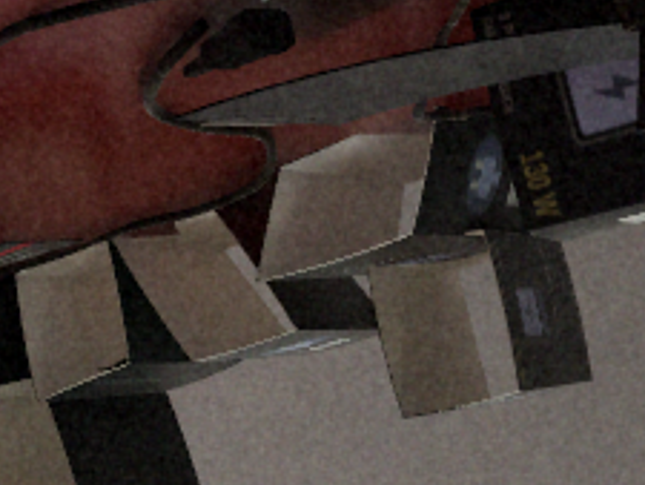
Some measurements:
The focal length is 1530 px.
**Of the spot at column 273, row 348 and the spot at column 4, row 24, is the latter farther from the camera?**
No

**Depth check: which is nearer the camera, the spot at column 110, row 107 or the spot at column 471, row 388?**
The spot at column 110, row 107

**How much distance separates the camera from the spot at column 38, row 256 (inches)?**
38.5 inches

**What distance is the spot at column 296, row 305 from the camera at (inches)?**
37.1 inches

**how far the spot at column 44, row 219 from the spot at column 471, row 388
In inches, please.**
13.0 inches

